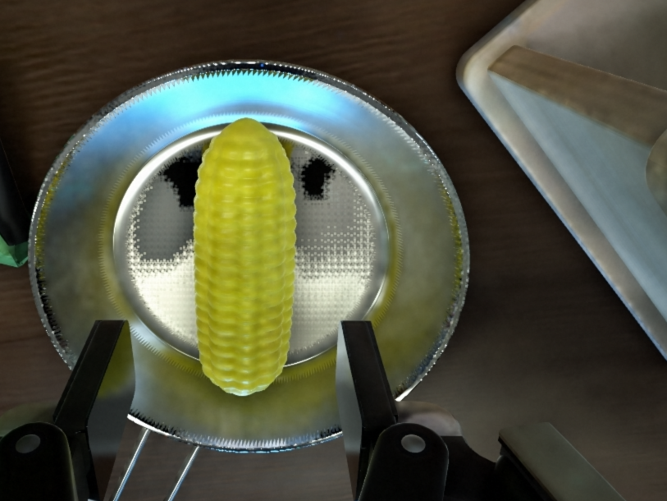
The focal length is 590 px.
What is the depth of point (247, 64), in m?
0.154
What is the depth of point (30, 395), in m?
0.237
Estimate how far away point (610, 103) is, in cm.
11.2
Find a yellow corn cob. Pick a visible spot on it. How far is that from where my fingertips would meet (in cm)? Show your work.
Where the fingertips would meet: at (234, 343), depth: about 14.9 cm
Yellow corn cob: at (236, 225), depth: about 16.6 cm
Ahead = object depth - fingertip depth = 16.6 - 14.9 = 1.7 cm
Right of the fingertips: about 0.0 cm
Down from the fingertips: about -3.1 cm
Total distance = sqrt(ahead^2 + right^2 + down^2) = sqrt(1.7^2 + 0.0^2 + (-3.1)^2) = 3.5 cm
